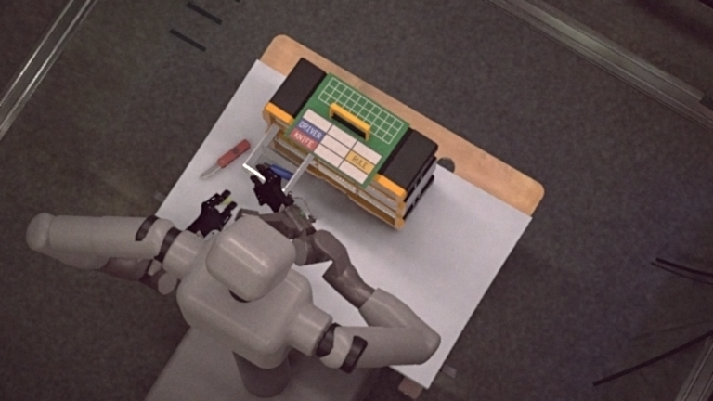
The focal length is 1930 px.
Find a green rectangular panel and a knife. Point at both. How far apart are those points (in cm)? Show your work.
Green rectangular panel: at (317, 135), depth ≈ 449.9 cm
Knife: at (223, 160), depth ≈ 479.9 cm
Gap across the image ≈ 24.7 cm
Depth gap = 479.9 - 449.9 = 30.0 cm
Distance = sqrt(gap across the image^2 + depth gap^2) = sqrt(24.7^2 + 30.0^2) = 38.9 cm
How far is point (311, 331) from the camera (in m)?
4.104
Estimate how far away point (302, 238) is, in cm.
435.9
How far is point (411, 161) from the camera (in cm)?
448.8
